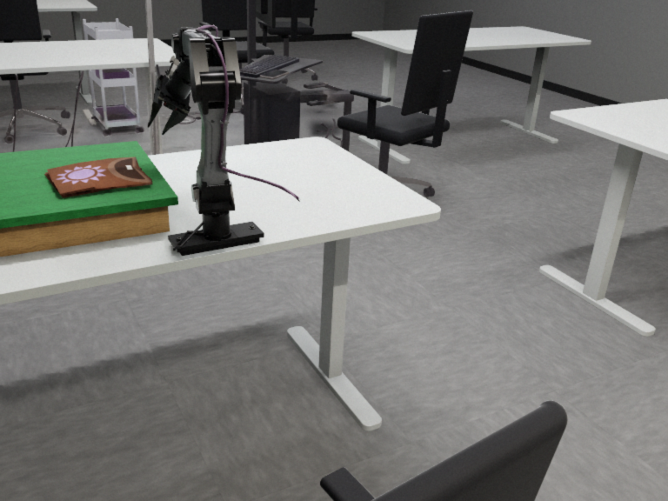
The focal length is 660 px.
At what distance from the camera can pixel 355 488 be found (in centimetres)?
100.2

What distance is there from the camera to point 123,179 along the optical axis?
62.06 inches

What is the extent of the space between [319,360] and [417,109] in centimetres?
153.4

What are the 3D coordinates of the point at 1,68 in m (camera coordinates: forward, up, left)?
(3.095, 0.852, 1.556)

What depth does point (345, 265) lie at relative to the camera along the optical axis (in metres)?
2.136

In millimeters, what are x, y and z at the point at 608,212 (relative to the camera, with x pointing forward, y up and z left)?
(2752, 157, -1141)

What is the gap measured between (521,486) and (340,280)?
5.213ft

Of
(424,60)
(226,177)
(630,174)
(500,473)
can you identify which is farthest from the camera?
(424,60)

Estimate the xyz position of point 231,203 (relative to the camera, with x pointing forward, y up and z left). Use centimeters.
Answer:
(150.3, 10.8, 23.2)

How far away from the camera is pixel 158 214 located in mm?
1561

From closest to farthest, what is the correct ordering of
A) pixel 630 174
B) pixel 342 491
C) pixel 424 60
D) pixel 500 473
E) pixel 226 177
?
pixel 500 473, pixel 342 491, pixel 226 177, pixel 630 174, pixel 424 60

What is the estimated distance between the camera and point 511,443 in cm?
53.1

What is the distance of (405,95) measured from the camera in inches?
126.91

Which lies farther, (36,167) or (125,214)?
(36,167)

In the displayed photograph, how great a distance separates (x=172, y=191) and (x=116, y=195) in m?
0.126

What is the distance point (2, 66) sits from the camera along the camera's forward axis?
3.129 meters

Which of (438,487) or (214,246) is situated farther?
(214,246)

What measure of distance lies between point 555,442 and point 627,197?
2.378m

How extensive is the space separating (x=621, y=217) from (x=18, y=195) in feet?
7.411

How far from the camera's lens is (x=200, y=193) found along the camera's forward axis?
4.850ft

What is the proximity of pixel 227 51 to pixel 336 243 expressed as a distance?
88.0 centimetres

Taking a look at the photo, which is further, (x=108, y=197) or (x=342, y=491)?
(x=108, y=197)

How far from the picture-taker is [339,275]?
2.140 meters
